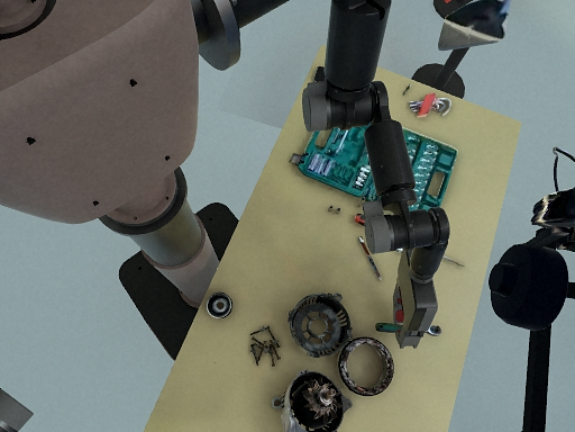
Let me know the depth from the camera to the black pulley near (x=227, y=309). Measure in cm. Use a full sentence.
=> In camera coordinates, the black pulley near (x=227, y=309) has a depth of 103.3 centimeters.
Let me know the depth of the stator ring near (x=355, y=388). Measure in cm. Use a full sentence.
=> In camera coordinates, the stator ring near (x=355, y=388) has a depth of 95.5 centimeters.
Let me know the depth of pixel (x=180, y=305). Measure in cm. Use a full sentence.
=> In camera coordinates, pixel (x=180, y=305) has a depth of 156.3 centimeters.
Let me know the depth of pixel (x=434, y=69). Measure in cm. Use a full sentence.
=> In camera coordinates, pixel (x=434, y=69) has a depth of 223.0 centimeters.
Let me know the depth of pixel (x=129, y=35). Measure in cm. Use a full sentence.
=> In camera coordinates, pixel (x=129, y=35) has a depth of 36.2 centimeters.
